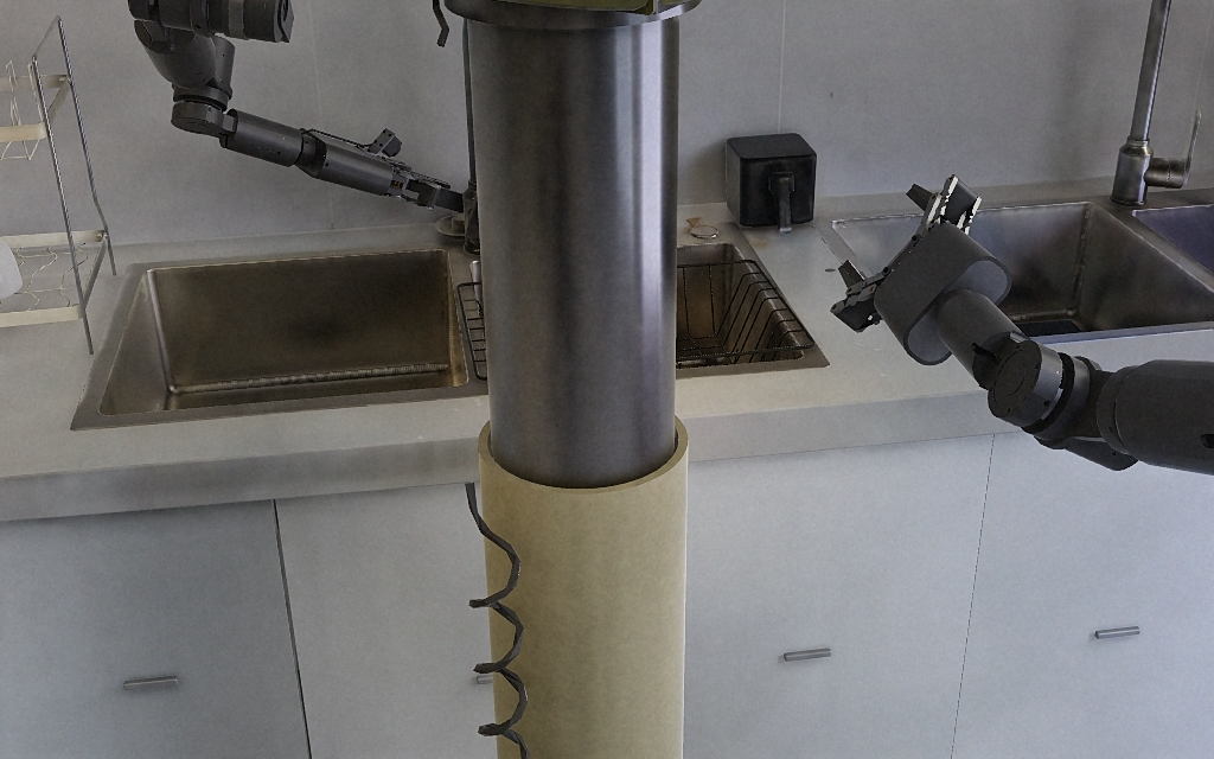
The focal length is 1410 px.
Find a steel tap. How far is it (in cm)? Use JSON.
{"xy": [1131, 185], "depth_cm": 188.8}
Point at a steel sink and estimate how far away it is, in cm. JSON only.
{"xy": [108, 344], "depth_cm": 155.8}
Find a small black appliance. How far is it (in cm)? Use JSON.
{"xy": [780, 167], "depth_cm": 180.6}
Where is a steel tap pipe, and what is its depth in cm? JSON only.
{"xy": [1149, 53], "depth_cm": 181.8}
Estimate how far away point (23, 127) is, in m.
1.405
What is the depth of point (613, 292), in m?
0.930
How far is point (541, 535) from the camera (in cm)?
100.8
